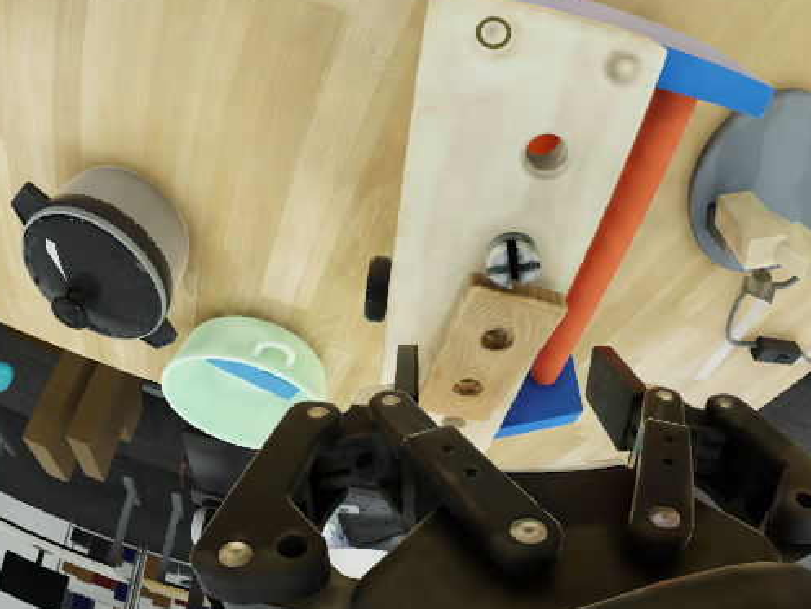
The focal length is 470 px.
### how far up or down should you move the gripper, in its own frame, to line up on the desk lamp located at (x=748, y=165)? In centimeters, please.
8.6 cm up.

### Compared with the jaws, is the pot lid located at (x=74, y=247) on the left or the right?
Left.

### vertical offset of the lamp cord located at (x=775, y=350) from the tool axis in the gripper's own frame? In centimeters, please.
7.5 cm down.

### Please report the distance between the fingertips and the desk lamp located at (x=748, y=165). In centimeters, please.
Roughly 22.4 cm.

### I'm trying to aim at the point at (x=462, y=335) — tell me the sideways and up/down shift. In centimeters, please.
1.4 cm left; 0.4 cm up.

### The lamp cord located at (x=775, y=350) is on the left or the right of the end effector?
Right.

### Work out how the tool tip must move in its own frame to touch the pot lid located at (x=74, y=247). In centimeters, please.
24.5 cm left; 3.9 cm up; 7.9 cm forward.

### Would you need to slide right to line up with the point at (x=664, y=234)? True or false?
True.

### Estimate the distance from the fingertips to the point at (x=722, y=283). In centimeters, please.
Roughly 27.0 cm.

